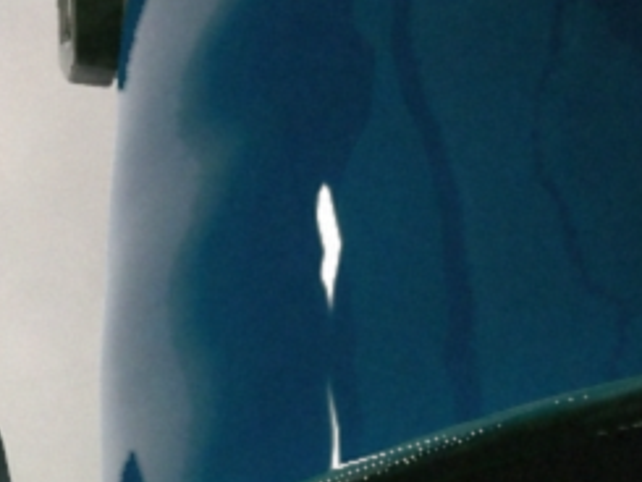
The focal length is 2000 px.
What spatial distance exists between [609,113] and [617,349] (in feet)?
0.06

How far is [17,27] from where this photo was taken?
1.965 feet

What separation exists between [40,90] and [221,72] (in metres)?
0.46

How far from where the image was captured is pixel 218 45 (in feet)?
0.50

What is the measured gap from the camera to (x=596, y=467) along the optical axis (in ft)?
0.68

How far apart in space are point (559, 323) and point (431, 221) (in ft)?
0.04

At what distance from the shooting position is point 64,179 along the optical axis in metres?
0.59

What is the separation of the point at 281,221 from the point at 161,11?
1.33 inches

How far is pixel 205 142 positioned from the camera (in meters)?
0.15

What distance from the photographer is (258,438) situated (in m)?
0.13

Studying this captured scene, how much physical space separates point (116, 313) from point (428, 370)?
0.125 feet

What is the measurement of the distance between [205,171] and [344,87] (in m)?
0.01

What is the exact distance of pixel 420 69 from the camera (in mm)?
136

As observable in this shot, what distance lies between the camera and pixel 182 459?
0.13 m

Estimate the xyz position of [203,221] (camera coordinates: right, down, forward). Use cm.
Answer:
(-0.8, -0.1, 14.3)

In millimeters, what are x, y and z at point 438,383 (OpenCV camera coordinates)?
(7, 9, 121)

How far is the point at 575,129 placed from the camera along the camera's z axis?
0.423ft

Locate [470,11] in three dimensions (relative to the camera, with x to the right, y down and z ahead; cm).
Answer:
(1.0, -1.6, 13.7)
